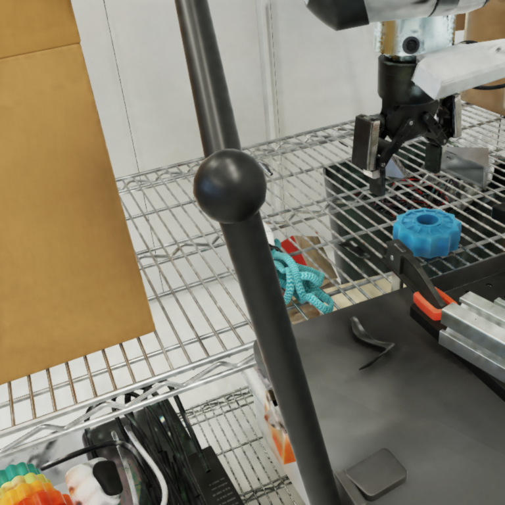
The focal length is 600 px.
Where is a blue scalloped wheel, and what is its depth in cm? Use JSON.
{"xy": [431, 226], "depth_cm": 74.0}
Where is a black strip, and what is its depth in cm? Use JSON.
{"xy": [355, 323], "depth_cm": 58.6}
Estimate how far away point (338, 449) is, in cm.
46.7
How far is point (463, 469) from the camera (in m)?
0.441
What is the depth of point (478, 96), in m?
1.181
